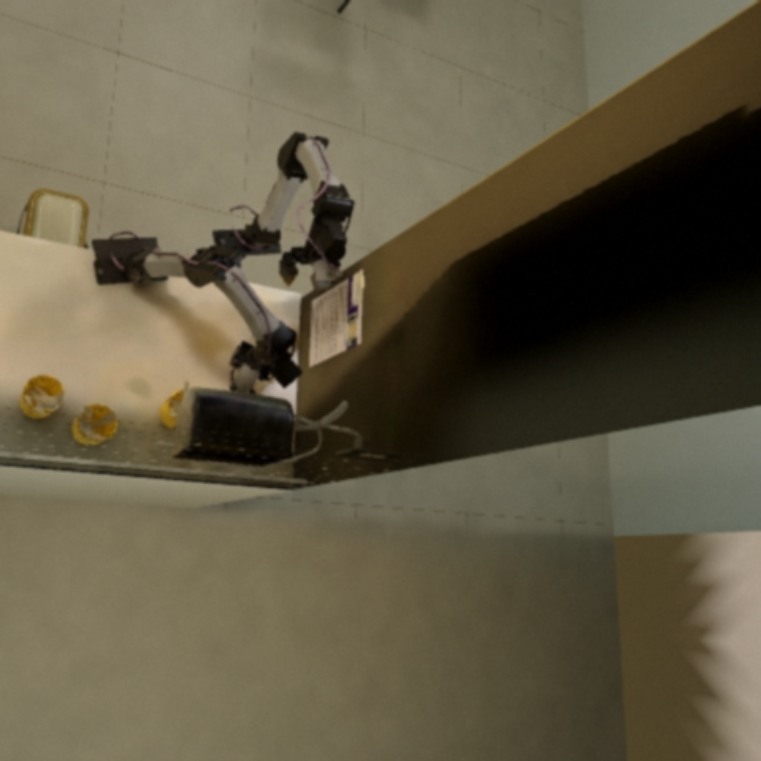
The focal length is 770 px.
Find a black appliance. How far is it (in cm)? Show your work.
Location: (233, 419)
Edges: (177, 421), (293, 432)
Size in the image = √((293 − 177)² + (432 − 421)²) = 117 px
True size ≈ 25.0 cm
Depth = focal length × true size ÷ size in the image = 770 × 25.0 ÷ 117 = 164.5 cm
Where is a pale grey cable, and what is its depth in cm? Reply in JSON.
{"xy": [333, 414], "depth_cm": 180.9}
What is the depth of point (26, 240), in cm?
202.4
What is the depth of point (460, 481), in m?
3.646
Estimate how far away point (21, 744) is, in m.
2.570
